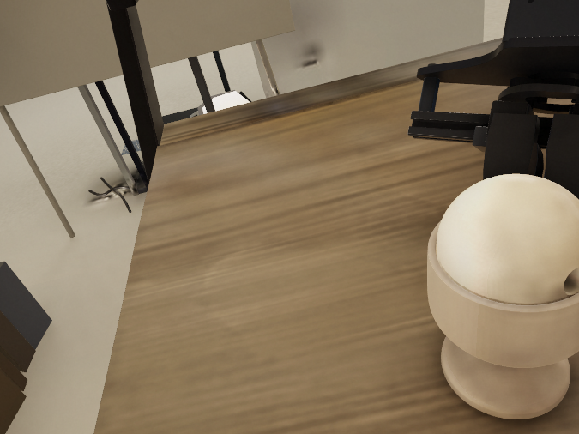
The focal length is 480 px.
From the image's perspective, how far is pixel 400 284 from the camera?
0.690 feet

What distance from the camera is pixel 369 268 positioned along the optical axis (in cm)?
22.1

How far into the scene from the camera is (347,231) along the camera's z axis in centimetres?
24.5

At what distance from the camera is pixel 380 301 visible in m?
0.20

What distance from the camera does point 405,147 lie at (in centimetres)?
29.4

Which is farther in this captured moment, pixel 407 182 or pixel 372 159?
pixel 372 159

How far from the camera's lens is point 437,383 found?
0.560ft

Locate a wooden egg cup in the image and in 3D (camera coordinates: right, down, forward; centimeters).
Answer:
[503, 372], at (7.0, 5.1, 15.7)

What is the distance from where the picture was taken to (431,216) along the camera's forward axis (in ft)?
0.79

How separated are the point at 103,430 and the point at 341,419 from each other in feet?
0.31

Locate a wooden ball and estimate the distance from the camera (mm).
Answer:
(496,250), 120 mm

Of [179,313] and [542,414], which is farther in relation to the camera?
[179,313]

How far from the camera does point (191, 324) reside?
21.8 centimetres

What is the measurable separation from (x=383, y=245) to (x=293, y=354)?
0.07m

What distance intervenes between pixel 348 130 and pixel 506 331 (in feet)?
0.72

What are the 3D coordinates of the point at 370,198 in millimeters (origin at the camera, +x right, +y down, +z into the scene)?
(44, -10, 262)

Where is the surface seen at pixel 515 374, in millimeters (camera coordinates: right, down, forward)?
(73, 51, 156)

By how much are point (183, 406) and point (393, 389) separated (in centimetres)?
8.0

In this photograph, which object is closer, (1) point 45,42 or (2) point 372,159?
(2) point 372,159
